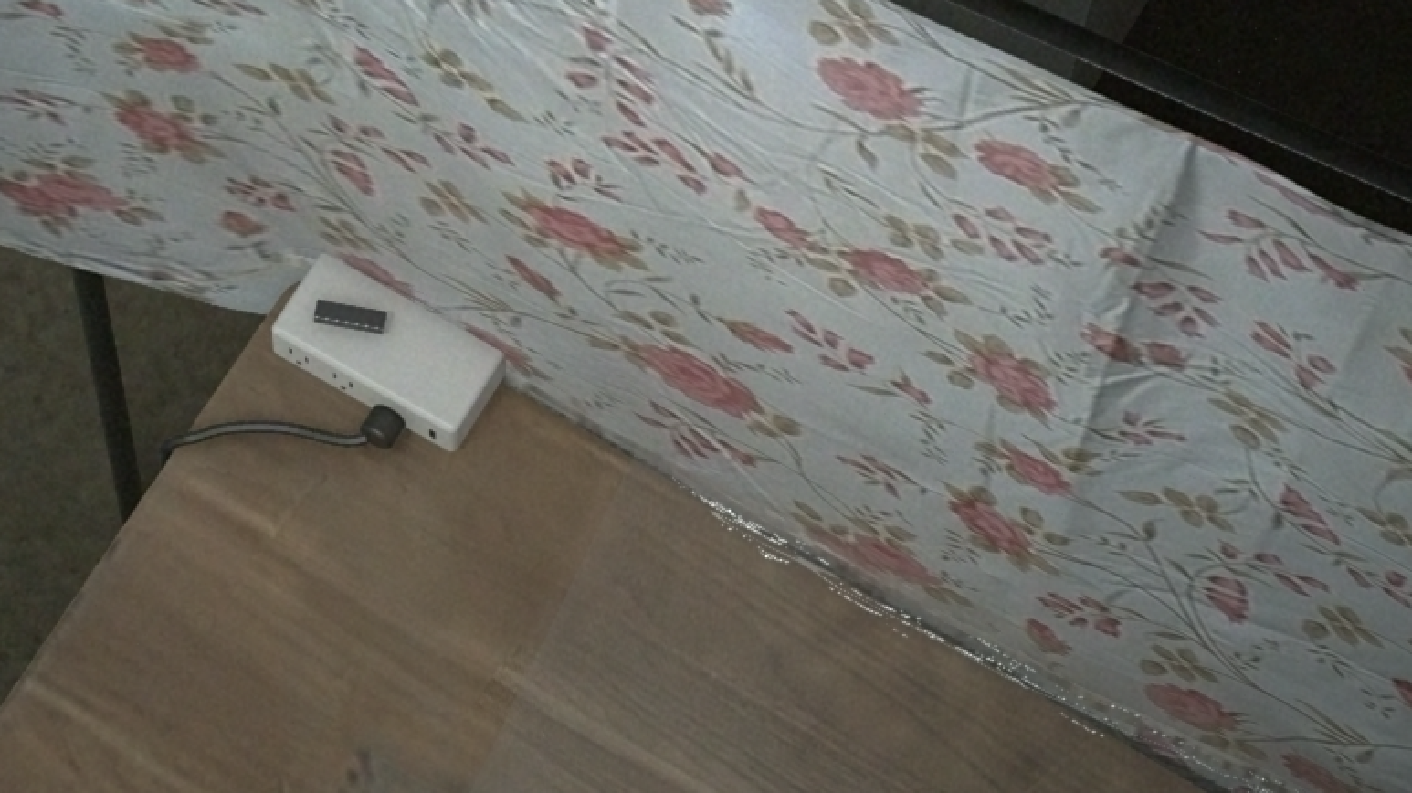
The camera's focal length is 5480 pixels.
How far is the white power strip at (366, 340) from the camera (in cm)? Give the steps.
Real size ≈ 14.2 cm
Edge pixels: (291, 298), (483, 406)
Size in the image = √((483 - 291)² + (406 - 298)²) = 220 px
Distance = focal length · real size / size in the image = 5480 · 14.2 / 220 = 353.7 cm
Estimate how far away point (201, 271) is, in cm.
359.7
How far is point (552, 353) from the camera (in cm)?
343.5
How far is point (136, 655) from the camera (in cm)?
347.0
